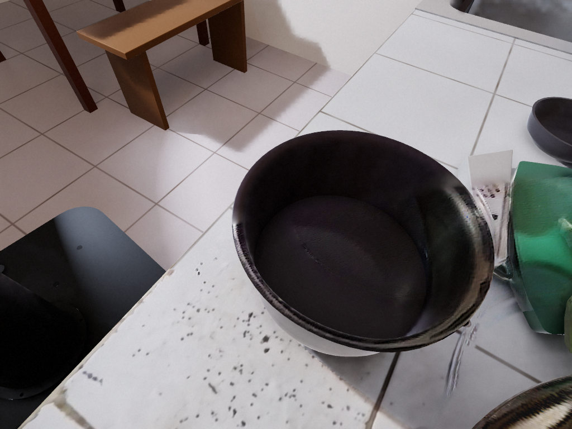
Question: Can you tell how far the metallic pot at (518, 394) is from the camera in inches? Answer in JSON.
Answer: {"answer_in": 5}

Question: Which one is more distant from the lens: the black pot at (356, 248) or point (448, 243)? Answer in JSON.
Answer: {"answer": "black pot at (356, 248)"}

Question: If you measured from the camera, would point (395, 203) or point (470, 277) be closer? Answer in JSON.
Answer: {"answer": "point (470, 277)"}

